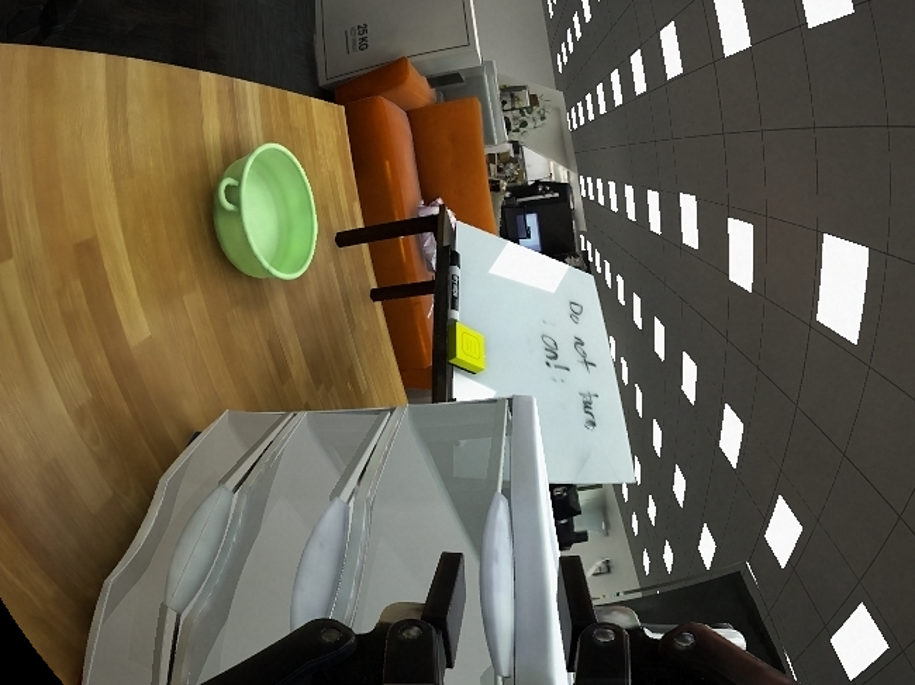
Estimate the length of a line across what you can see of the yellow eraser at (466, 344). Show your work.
Actual size ≈ 5.4 cm
Opposite edges: (465, 371), (467, 327)
Size in pixels = √((467 − 465)² + (371 − 327)²) = 44 px
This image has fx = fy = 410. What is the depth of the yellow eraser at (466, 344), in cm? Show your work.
Distance = focal length × actual size ÷ size in pixels = 410 × 5.4 ÷ 44 = 50.3 cm
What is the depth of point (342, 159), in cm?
70.5
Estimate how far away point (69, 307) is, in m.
0.167
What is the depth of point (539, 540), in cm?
15.5
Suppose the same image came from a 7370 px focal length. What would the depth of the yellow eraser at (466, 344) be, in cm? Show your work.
Distance = focal length × actual size ÷ size in pixels = 7370 × 5.4 ÷ 44 = 904.5 cm
